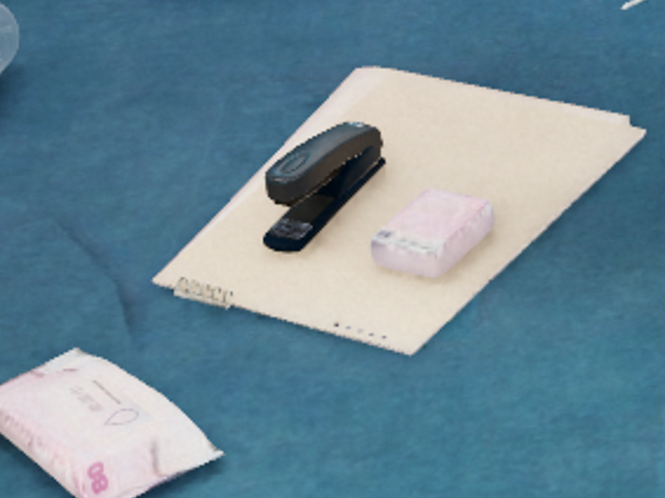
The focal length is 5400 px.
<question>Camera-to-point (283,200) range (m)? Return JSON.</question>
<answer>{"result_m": 3.70}</answer>
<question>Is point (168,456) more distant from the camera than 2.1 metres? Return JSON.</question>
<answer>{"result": true}</answer>
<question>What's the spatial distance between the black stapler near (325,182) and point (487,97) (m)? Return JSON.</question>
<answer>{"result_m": 0.17}</answer>
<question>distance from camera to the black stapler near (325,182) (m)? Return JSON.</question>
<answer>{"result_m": 3.74}</answer>
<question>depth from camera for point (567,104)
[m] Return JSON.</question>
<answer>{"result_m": 3.83}</answer>
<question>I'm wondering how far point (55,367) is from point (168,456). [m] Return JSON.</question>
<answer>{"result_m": 0.14}</answer>
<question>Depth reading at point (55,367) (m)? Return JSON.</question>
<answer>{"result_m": 3.63}</answer>
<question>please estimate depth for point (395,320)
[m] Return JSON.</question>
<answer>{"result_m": 3.63}</answer>
